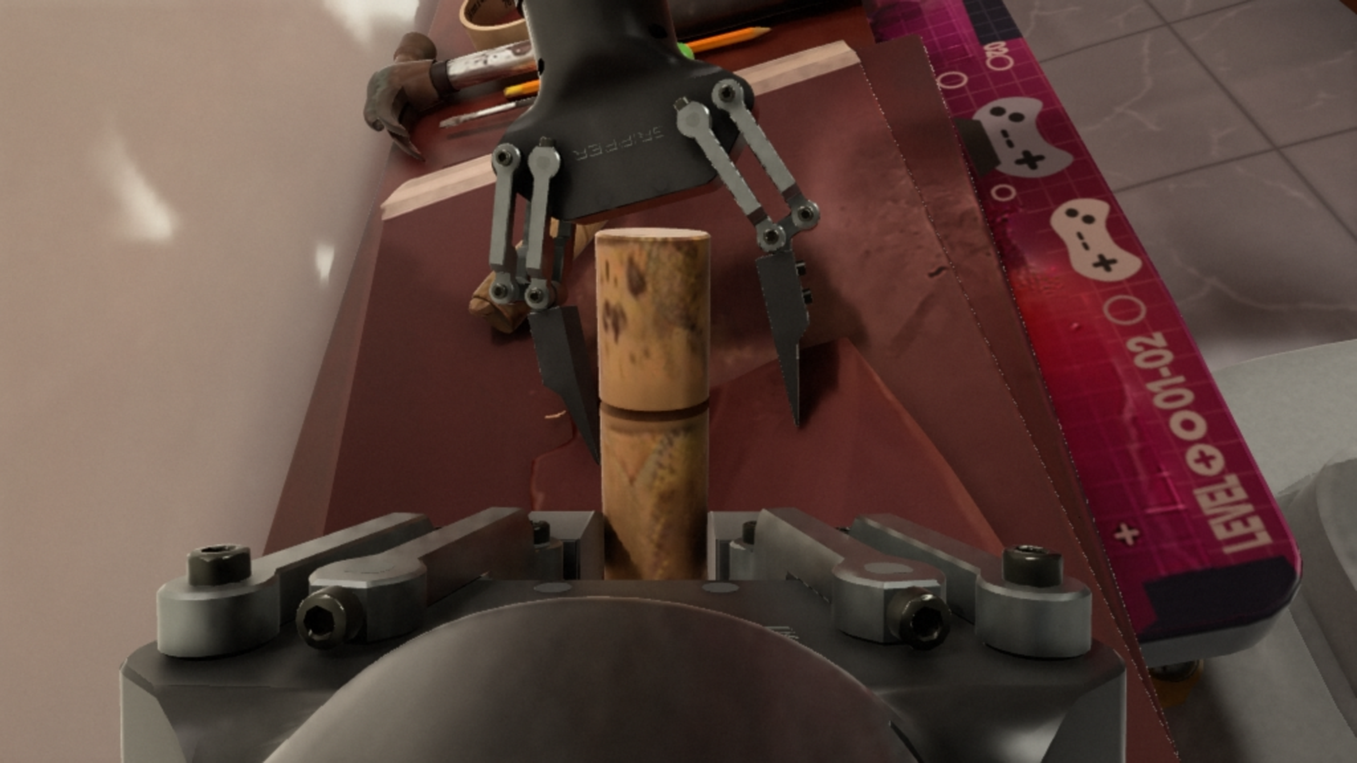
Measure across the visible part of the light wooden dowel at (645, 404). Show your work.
True size: about 2.3 cm
Edge pixels: (600, 404), (708, 404)
Size in the image = 708 - 600 = 108 px
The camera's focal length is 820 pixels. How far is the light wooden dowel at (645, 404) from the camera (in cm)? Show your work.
Distance from the camera = focal length * true size / size in the image = 820 * 2.3 / 108 = 17.5 cm
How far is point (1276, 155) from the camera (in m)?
1.173
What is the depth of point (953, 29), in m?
0.438
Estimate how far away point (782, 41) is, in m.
0.458
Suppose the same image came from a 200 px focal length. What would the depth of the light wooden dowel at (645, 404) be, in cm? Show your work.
Distance from the camera = focal length * true size / size in the image = 200 * 2.3 / 108 = 4.3 cm
